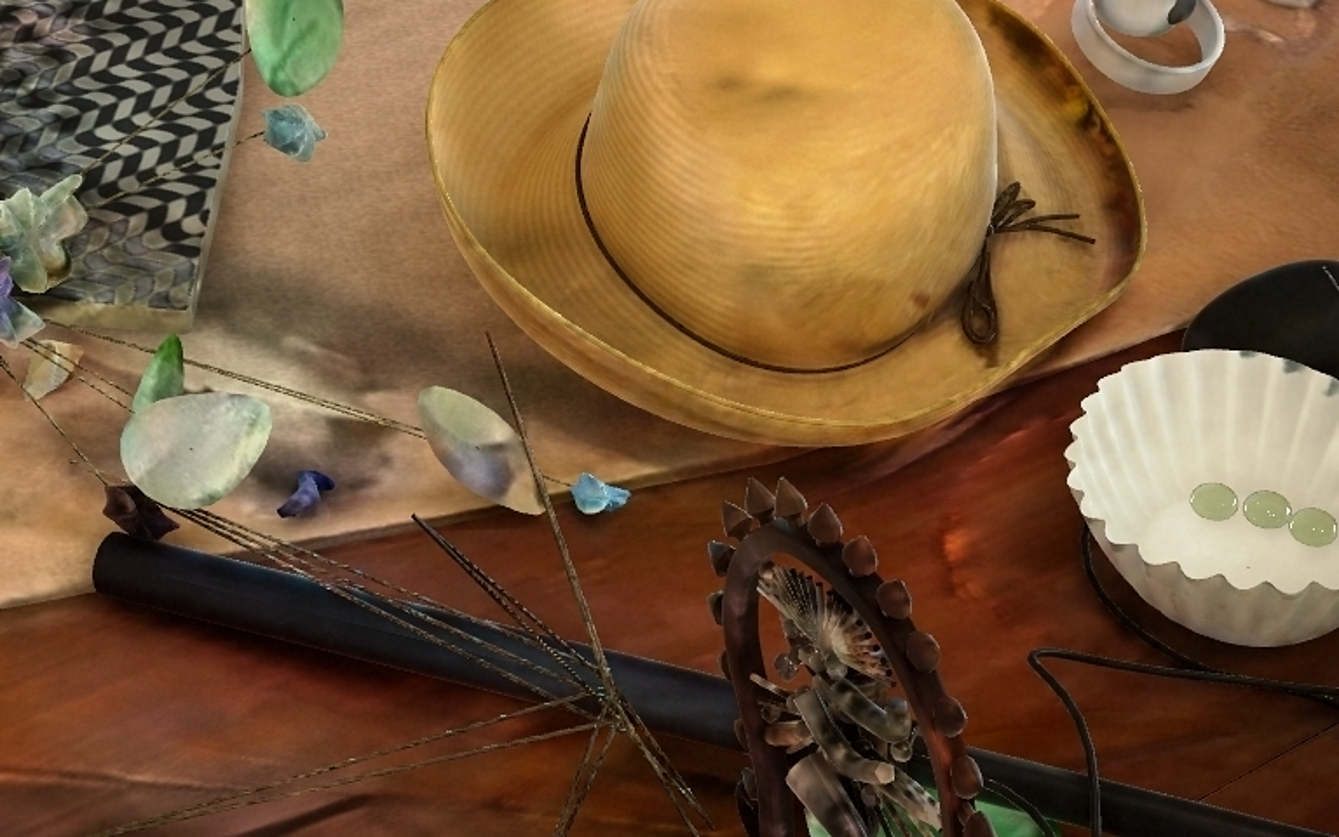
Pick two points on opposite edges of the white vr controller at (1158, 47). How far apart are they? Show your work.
Real size ~ 7.0 cm
Endpoints: (1079, 47), (1223, 47)
Size in the image = 1223 - 1079 = 144 px
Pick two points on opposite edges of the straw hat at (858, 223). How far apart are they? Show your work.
Real size ~ 30.9 cm
Endpoints: (448, 223), (1145, 223)
Size in the image = 1145 - 448 = 697 px
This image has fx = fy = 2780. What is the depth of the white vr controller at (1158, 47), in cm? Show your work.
Depth = focal length * real size / size in the image = 2780 * 7.0 / 144 = 135.1 cm
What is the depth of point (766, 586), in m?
0.84
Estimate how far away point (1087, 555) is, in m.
1.09
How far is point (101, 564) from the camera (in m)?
1.06
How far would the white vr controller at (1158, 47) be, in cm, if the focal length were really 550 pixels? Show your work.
Depth = focal length * real size / size in the image = 550 * 7.0 / 144 = 26.7 cm
